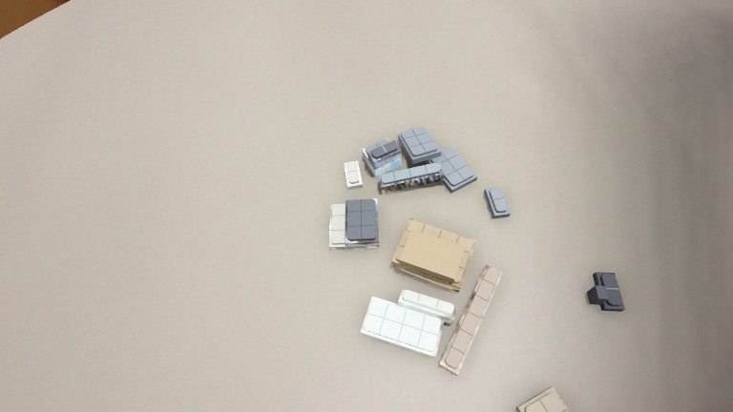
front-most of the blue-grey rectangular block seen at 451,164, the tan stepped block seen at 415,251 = the tan stepped block
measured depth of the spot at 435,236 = 6 inches
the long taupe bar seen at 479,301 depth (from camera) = 6 inches
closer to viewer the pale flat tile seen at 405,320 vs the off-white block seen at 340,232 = the pale flat tile
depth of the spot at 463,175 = 7 inches
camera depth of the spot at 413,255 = 6 inches
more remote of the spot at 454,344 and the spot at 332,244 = the spot at 332,244
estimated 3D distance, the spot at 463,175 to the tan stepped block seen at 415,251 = 2 inches
